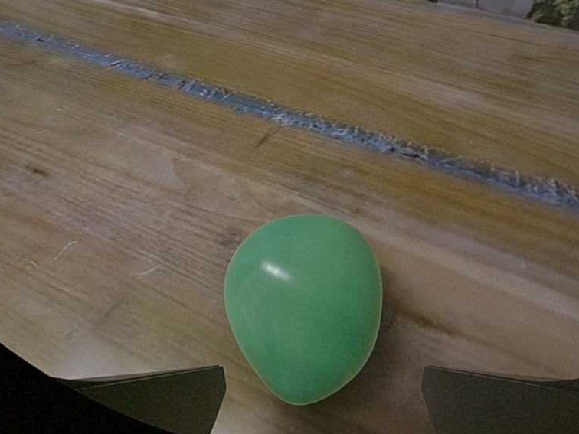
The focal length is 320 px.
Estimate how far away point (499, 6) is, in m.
0.362
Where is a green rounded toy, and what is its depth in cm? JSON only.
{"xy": [280, 282], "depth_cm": 10.8}
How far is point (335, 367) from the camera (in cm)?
11.4
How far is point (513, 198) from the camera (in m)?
0.216
